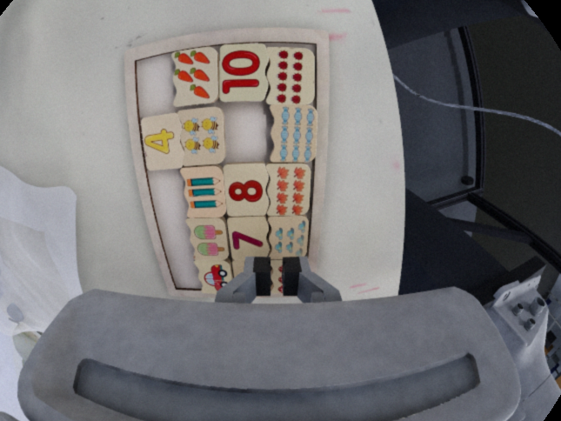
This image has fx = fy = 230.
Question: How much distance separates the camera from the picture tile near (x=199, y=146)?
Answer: 133 mm

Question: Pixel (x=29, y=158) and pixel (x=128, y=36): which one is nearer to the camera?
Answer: pixel (x=128, y=36)

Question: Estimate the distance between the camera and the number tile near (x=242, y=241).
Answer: 162 mm

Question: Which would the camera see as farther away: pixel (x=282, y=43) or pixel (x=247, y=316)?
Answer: pixel (x=282, y=43)

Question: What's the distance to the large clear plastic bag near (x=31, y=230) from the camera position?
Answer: 127 mm

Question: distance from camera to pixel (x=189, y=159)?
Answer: 135 mm

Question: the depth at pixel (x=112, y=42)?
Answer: 102 mm

